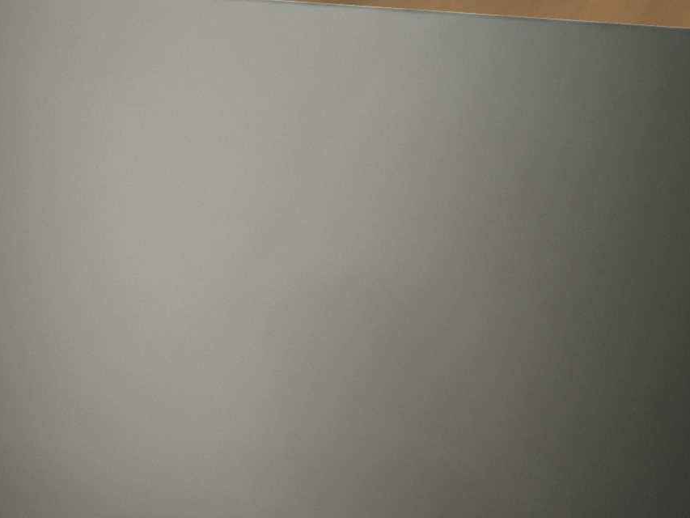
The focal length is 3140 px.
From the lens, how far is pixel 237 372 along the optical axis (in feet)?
1.796

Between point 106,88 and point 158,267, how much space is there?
0.081 metres

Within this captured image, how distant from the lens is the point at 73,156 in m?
0.627

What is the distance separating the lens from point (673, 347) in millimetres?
546

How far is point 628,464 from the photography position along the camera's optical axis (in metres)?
0.513

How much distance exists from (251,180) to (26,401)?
0.289ft

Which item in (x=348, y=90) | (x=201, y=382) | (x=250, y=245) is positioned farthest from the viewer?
(x=348, y=90)

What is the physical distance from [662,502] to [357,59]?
0.183m

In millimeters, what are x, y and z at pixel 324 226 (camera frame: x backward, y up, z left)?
(-594, 6, 4)

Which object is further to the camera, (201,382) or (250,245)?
(250,245)

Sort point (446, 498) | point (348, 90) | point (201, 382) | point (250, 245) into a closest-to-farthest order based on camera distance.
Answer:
1. point (446, 498)
2. point (201, 382)
3. point (250, 245)
4. point (348, 90)

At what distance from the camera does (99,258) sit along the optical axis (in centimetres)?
58.8

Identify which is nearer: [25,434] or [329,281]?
[25,434]

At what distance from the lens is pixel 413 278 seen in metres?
0.574

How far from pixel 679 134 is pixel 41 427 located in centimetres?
15.4

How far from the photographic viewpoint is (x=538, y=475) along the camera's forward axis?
512 millimetres

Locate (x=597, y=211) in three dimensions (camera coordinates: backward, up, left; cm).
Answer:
(-59.2, 0.9, -4.8)

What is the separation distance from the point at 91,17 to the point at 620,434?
21.1cm

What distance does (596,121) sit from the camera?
626 millimetres

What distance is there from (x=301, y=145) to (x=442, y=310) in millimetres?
75

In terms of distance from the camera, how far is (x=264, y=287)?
574 mm

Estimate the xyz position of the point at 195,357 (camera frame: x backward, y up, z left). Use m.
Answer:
(-0.553, -0.017, 0.026)

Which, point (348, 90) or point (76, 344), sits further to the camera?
point (348, 90)
